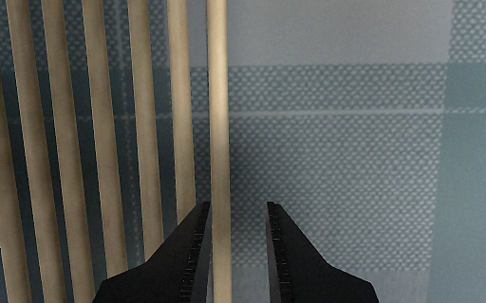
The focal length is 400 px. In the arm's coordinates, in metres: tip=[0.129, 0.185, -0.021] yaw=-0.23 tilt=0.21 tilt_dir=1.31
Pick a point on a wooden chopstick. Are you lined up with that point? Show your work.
Wooden chopstick: pixel (82, 286)
Where the gripper would land: (239, 180)
Gap right in the picture ~ -0.046 m
Gap up in the picture ~ -0.031 m
Picture right, in the arm's axes = (cos(yaw), sin(yaw)) = (cos(-0.23), sin(-0.23)) = (0.974, -0.228)
Picture up, in the arm's axes = (-sin(yaw), cos(yaw)) = (0.228, 0.974)
Move = gap right * picture right + gap up * picture up = -0.046 * (0.974, -0.228) + (-0.031) * (0.228, 0.974) = (-0.052, -0.020) m
Target = tip + move = (0.129, 0.185) + (-0.052, -0.020) = (0.077, 0.165) m
Length of the move = sqrt((-0.052)**2 + (-0.020)**2) = 0.056 m
Lined up (within 0.02 m)? 0.056 >= 0.02, so no
